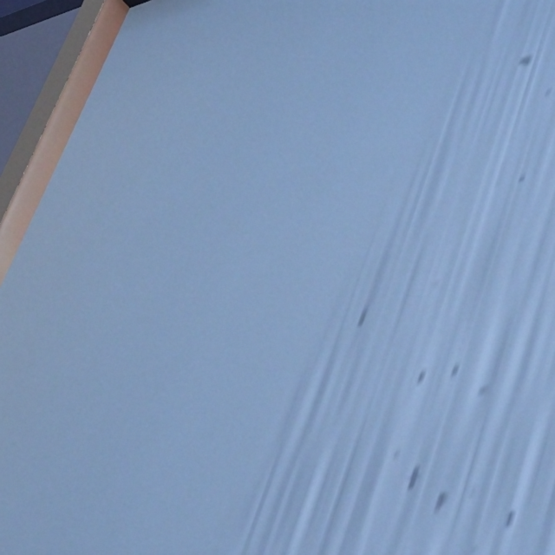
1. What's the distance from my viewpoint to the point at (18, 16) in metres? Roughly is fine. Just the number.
0.73
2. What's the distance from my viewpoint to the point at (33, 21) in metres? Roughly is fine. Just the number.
0.72
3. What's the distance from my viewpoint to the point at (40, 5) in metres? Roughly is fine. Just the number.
0.73
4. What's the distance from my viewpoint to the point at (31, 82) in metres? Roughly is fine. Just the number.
0.70
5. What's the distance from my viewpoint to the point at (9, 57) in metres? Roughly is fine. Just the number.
0.72
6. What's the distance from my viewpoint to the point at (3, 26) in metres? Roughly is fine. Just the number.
0.74
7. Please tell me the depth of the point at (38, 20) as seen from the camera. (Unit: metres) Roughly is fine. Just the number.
0.72
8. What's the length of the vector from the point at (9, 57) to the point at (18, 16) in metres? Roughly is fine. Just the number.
0.02
